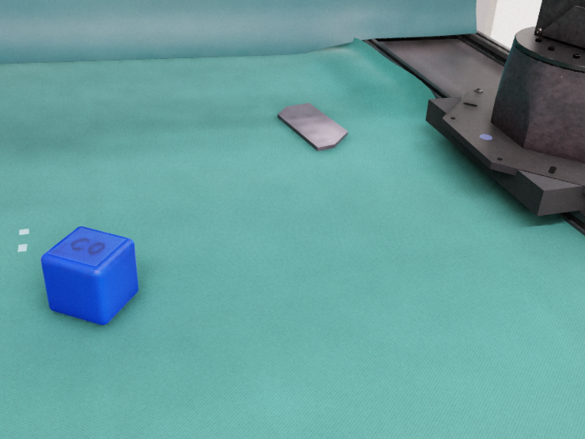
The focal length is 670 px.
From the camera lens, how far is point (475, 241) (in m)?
0.49

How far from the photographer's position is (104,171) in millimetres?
561

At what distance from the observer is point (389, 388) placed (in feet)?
1.18

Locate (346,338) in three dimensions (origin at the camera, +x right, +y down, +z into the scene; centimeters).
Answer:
(3.2, 7.0, 39.4)

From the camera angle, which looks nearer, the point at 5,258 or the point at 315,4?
the point at 5,258

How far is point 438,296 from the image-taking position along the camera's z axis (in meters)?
0.43

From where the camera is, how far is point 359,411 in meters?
0.35

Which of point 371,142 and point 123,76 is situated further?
point 123,76

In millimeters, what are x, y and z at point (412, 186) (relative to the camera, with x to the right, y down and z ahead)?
(102, -28, 562)

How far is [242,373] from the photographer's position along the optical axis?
14.42 inches

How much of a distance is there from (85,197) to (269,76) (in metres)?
0.33

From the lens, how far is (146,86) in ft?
2.42

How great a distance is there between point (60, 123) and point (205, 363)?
1.186 ft

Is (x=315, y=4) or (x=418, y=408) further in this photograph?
(x=315, y=4)

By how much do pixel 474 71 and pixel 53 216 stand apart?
22.15 inches

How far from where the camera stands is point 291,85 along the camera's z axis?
0.76 meters

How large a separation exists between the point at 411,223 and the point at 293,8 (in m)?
0.44
